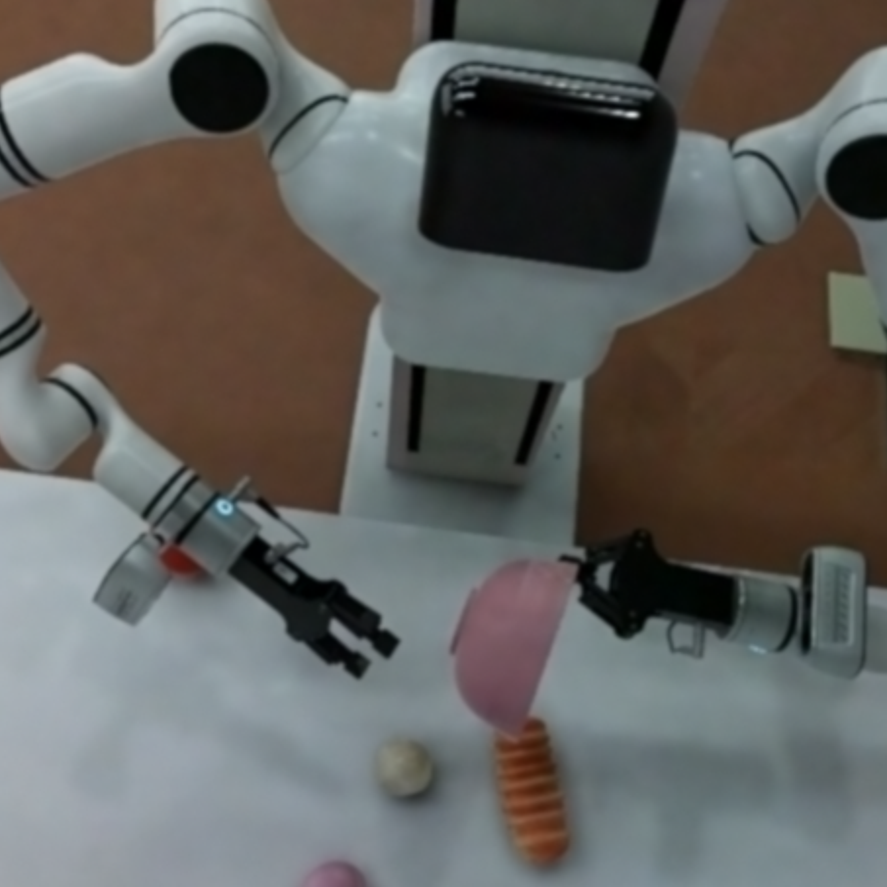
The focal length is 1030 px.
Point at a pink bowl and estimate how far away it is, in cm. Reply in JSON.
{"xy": [515, 615], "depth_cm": 77.1}
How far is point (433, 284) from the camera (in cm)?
80.1
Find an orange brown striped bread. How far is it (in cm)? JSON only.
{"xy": [533, 811], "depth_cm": 103.1}
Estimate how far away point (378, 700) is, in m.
1.107
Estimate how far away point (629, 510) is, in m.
1.997
